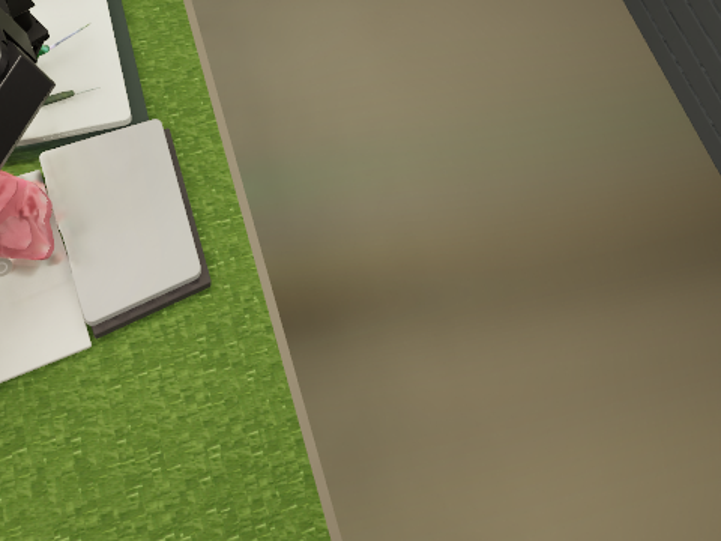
How far does the camera sit from the point at 77,302?
A) 2.31 metres
B) 1.36 metres
C) 0.80 metres
D) 0.47 metres
B)
Roughly how far is the point at 90,74 from the point at 36,182 in the actual scene?
A) 0.10 metres
B) 0.23 metres
C) 0.35 metres
D) 0.15 metres
B)
What depth would a depth sensor at the camera report for the point at 90,74?
A) 2.89 metres
B) 1.53 metres
B)
depth of the point at 11,38
A) 4.92 metres
B) 1.14 metres
C) 2.36 metres
D) 0.55 metres
B)
Does the point at 29,155 sit beyond the 0.67 metres mark from the camera?
A) Yes
B) No
A)
Would you say the point at 36,182 sits under 0.8 metres away from the camera?
A) Yes
B) No
B)
Taking 2.6 metres as the threshold, is the point at 27,289 beyond it from the camera?
A) Yes
B) No
B)
How far is the point at 5,283 located from the point at 11,38?
A) 0.42 metres
B) 0.83 metres
A)
